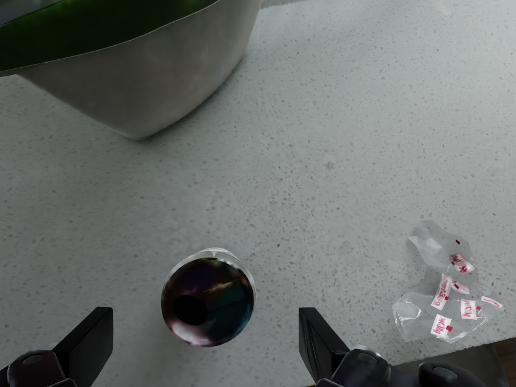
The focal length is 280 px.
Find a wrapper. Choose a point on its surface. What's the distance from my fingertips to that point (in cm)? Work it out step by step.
Where the fingertips would meet: at (206, 315), depth ≈ 14.0 cm
Wrapper: at (418, 311), depth ≈ 27.8 cm
Forward = object depth − fingertip depth = 27.8 − 14.0 = 13.8 cm
Right of the fingertips ≈ 20.8 cm
Down from the fingertips ≈ 5.8 cm
Straight-line distance = √(forward² + right² + down²) = √(13.8² + 20.8² + 5.8²) = 25.6 cm
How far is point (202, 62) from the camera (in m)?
0.241
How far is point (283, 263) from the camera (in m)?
0.310
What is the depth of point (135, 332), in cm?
29.8
